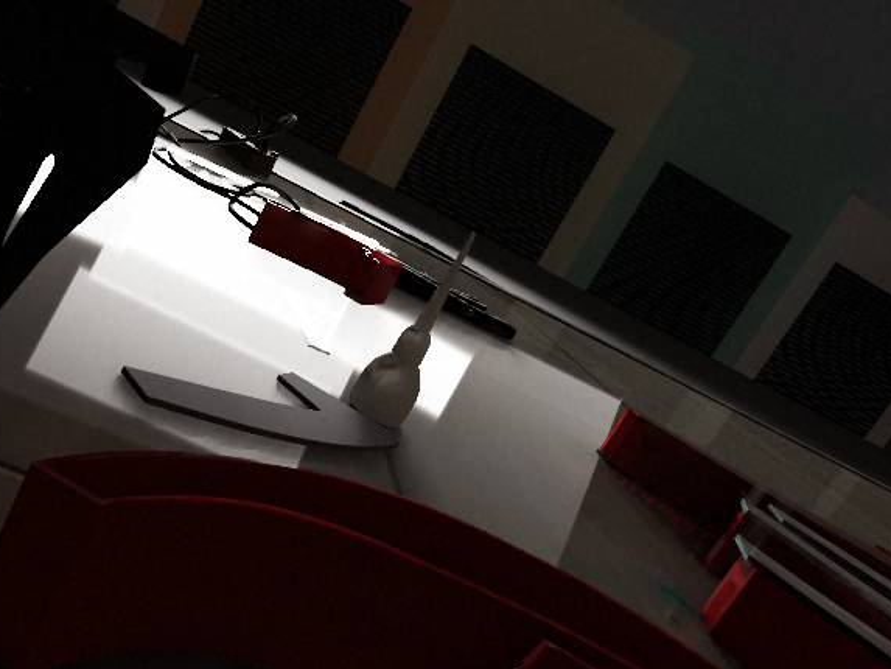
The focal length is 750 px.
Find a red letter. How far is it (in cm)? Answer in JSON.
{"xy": [709, 475], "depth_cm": 53.2}
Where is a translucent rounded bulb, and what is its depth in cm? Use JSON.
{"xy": [380, 392], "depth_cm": 39.0}
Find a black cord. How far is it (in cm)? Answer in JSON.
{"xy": [223, 192], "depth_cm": 81.0}
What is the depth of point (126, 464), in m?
0.160
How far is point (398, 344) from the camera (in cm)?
39.4
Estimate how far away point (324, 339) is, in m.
0.495
